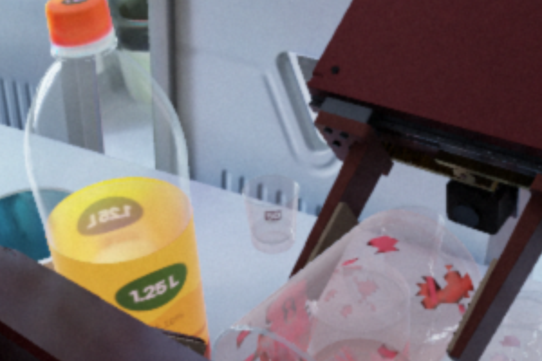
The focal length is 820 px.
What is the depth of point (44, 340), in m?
0.158
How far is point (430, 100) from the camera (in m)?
0.325
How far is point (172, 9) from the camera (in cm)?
74.6
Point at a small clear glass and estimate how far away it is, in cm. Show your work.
Pixel: (270, 215)
Edges: (271, 173), (271, 254)
Span in the image = 254 - 173 = 81 px
Physical span ≈ 6.7 cm
Depth = focal length * physical span / span in the image = 820 * 6.7 / 81 = 67.8 cm
